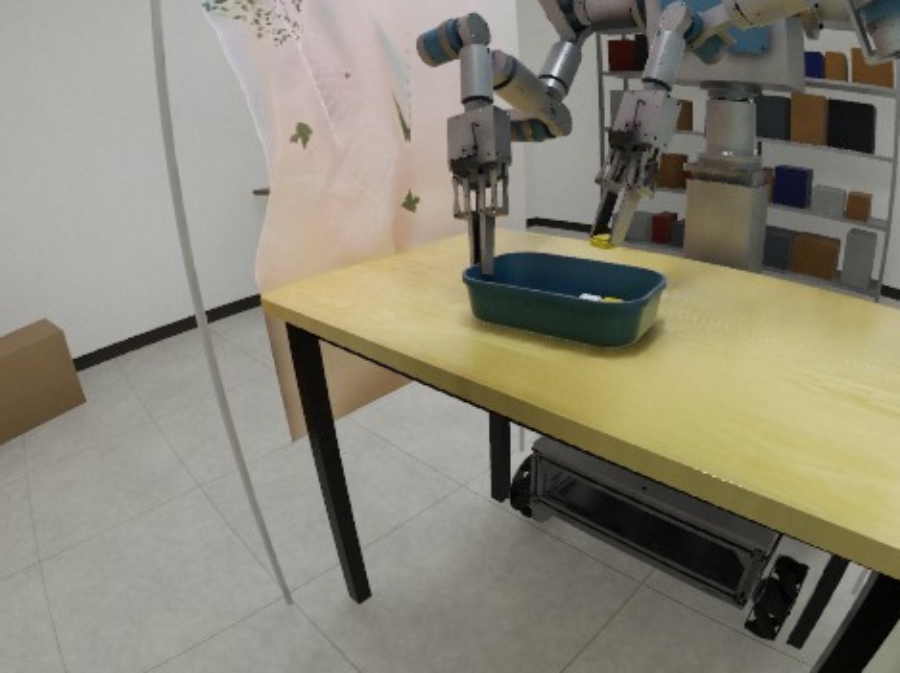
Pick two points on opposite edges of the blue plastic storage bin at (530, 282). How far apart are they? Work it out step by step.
Real size ≈ 23.4 cm
Edges: (464, 283), (657, 312)
Apparent size = √((657 - 464)² + (312 - 283)²) = 195 px
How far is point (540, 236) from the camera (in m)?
1.112
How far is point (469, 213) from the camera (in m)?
0.704
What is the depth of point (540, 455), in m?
1.161
